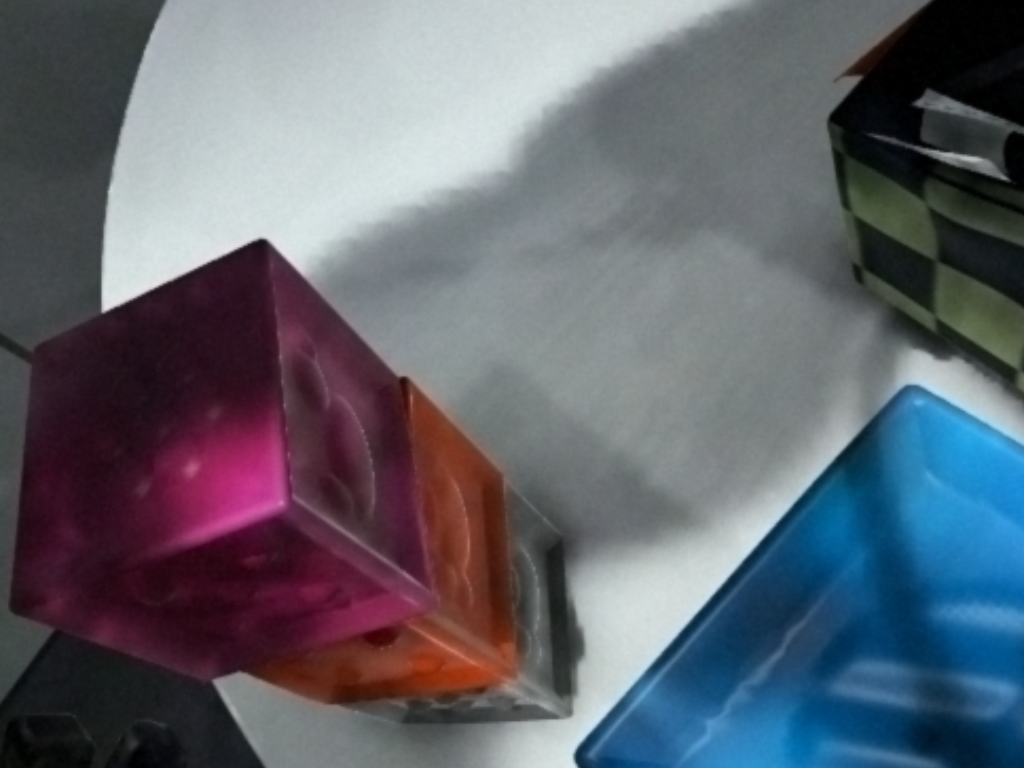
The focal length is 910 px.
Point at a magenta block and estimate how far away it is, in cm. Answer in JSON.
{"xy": [233, 489], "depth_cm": 13.9}
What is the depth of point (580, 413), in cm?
29.6
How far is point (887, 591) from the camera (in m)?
0.09
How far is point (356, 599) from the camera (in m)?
0.17
